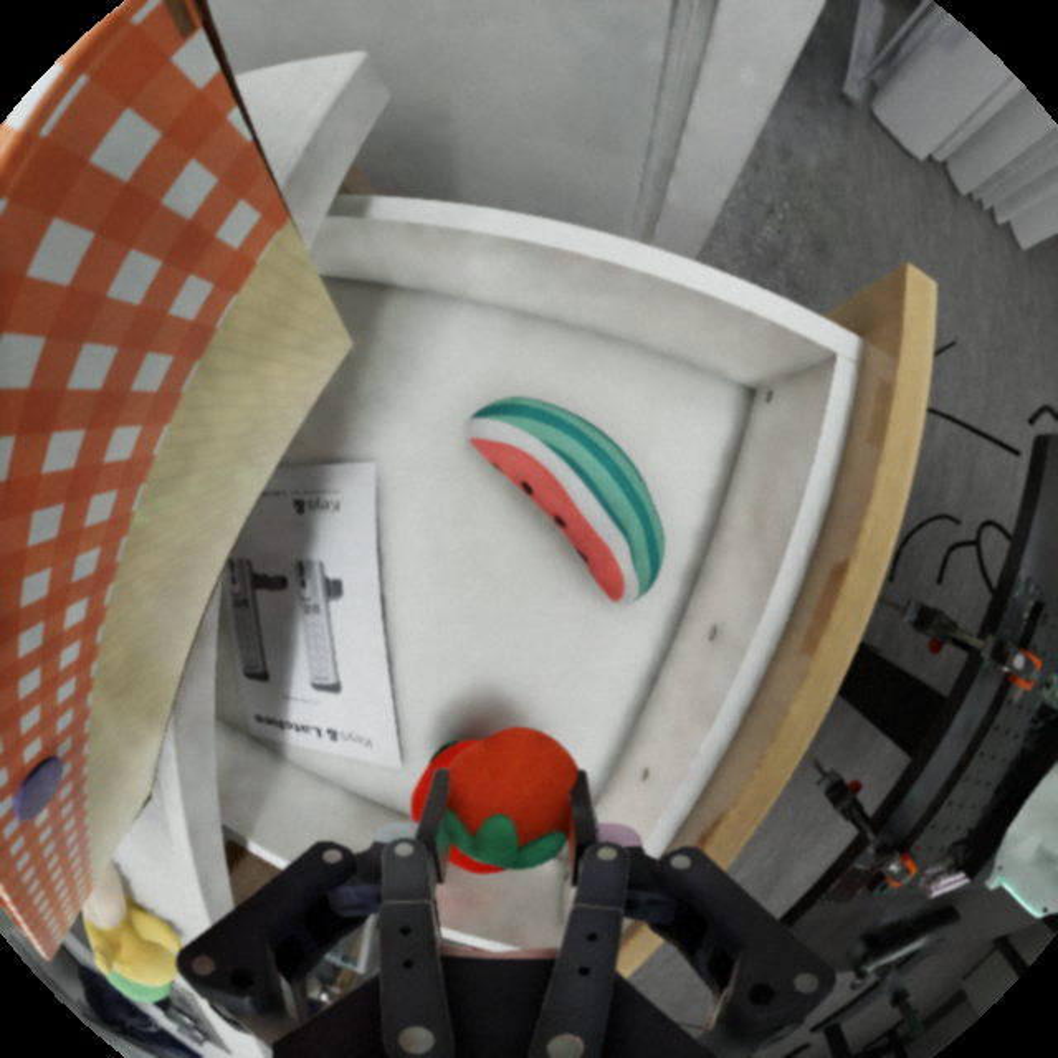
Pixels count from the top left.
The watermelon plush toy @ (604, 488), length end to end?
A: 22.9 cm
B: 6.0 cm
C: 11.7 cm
C

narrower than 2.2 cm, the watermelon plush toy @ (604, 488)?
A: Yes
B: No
B

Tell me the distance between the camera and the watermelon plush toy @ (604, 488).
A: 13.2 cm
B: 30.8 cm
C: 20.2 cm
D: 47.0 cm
C

